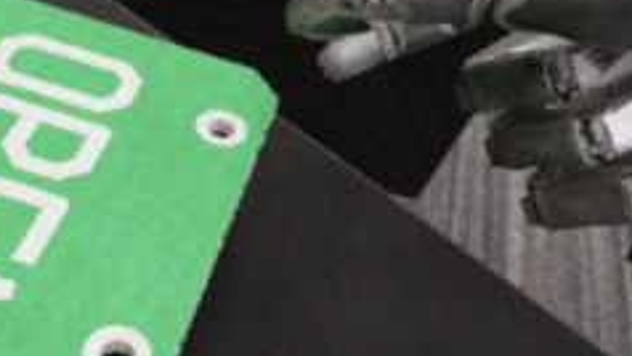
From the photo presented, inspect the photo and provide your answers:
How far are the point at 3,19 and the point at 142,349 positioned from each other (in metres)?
0.145

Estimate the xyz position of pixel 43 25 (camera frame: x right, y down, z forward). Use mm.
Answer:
(-95, -53, 330)

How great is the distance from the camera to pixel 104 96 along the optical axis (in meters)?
0.310

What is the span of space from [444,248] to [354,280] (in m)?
0.045

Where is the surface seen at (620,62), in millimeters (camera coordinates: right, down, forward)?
(89, -34, 288)

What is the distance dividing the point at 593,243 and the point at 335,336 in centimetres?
129.2

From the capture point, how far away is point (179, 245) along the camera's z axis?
0.271 meters

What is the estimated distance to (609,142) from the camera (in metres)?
0.291

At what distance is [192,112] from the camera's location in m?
0.314

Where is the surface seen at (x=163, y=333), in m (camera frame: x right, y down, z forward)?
(-0.040, 0.041, 0.248)

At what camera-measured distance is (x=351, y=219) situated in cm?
38.9

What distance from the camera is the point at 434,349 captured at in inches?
13.79

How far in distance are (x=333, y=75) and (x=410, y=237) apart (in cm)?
7.6

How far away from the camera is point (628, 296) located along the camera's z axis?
58.63 inches

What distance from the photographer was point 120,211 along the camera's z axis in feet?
0.905

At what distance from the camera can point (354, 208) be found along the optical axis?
0.394 metres
